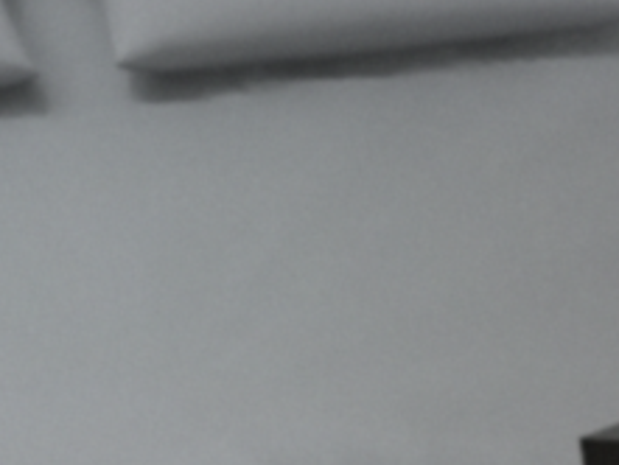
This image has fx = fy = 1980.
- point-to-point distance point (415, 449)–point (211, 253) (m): 0.36
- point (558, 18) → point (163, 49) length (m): 0.45
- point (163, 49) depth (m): 2.13
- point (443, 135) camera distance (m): 2.08
